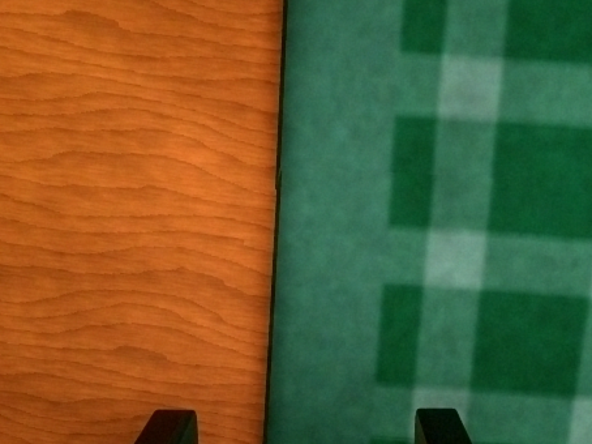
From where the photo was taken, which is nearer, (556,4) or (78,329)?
(556,4)

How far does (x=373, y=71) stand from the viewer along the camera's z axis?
0.14 meters

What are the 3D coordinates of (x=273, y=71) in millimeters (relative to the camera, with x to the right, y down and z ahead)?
(-5, -36, 142)

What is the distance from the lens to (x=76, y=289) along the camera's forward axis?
0.15m

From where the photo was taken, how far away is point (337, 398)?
14.7 centimetres

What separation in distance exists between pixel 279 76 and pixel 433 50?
0.04 metres

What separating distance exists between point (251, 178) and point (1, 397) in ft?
0.28

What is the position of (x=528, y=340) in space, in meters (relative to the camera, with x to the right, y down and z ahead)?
(0.058, 0.029, 0.143)

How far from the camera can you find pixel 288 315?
0.14 metres

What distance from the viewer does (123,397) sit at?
0.506 ft

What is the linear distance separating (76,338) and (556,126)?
5.09 inches

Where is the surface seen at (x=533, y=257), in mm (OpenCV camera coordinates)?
(58, 9, 140)

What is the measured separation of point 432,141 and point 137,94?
71 millimetres

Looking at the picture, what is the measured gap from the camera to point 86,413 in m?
0.15

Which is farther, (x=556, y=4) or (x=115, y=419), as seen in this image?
(x=115, y=419)

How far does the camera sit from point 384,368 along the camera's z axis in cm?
14.5

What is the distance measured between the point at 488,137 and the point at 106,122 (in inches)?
3.59

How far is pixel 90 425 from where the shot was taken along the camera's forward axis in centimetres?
15.6

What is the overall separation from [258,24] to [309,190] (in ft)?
0.13

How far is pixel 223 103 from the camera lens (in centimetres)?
14.3
